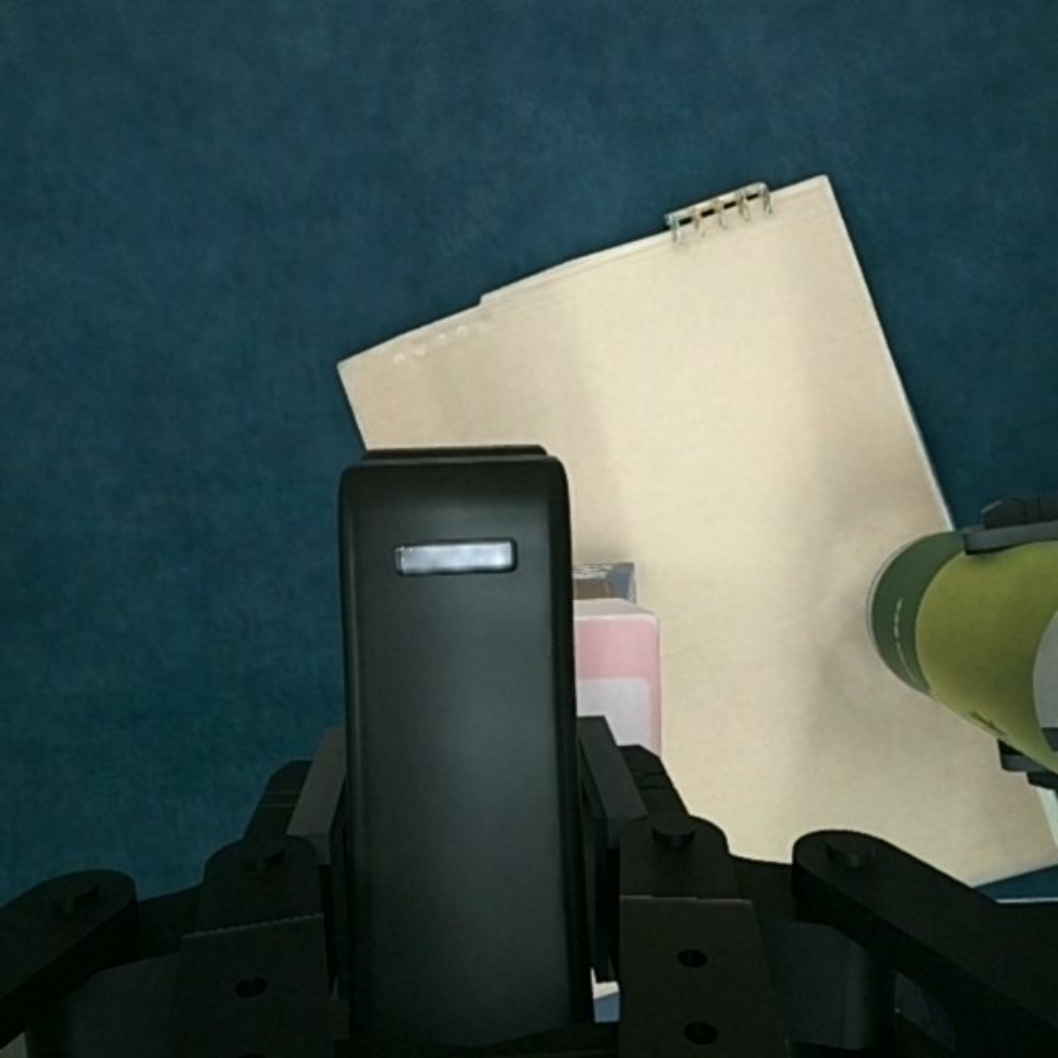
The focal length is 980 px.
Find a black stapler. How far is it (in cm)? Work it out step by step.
Location: (438, 903)
Edges: (345, 748), (578, 743)
Span in pixels = sqrt((578 - 345)^2 + (748 - 743)^2) = 233 px
Actual span: about 2.6 cm
Distance from the camera = focal length * actual span / span in pixels = 980 * 2.6 / 233 = 10.9 cm
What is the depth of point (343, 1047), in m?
0.081
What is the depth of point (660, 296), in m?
0.401
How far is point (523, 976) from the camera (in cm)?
10.7
